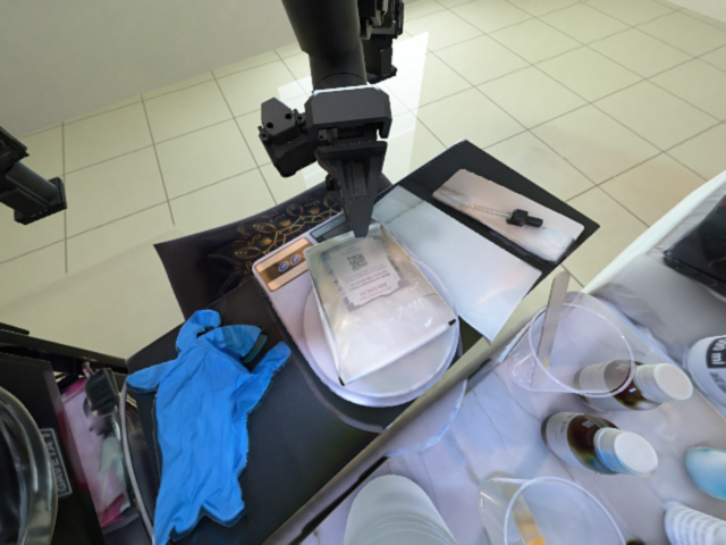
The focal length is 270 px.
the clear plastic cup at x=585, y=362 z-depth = 242 millimetres
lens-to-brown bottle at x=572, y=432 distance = 221 millimetres
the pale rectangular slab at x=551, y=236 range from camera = 328 millimetres
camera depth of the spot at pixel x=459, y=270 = 319 millimetres
